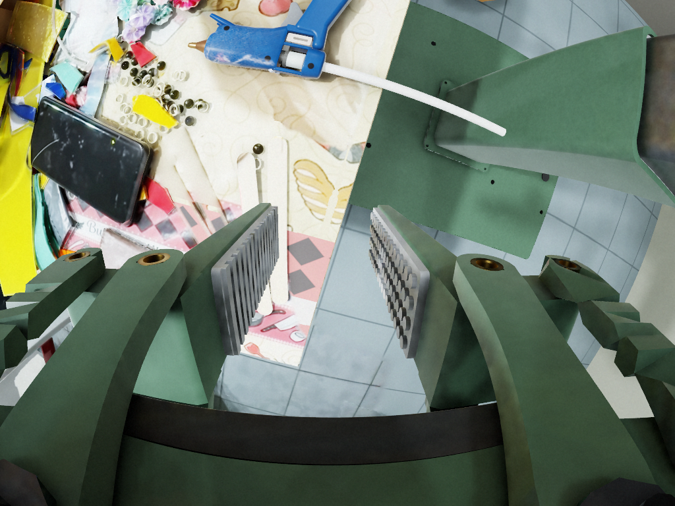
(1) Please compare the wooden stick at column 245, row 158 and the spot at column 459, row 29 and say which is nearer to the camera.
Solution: I'd say the wooden stick at column 245, row 158.
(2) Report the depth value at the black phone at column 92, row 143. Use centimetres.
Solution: The depth is 18.8 centimetres.
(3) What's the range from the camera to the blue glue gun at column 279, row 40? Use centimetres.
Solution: 17.0 centimetres or so.
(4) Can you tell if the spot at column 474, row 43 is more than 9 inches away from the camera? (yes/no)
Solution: yes
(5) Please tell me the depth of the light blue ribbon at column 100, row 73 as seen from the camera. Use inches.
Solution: It's about 6.9 inches away.
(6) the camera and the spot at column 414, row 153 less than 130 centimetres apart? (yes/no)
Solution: yes
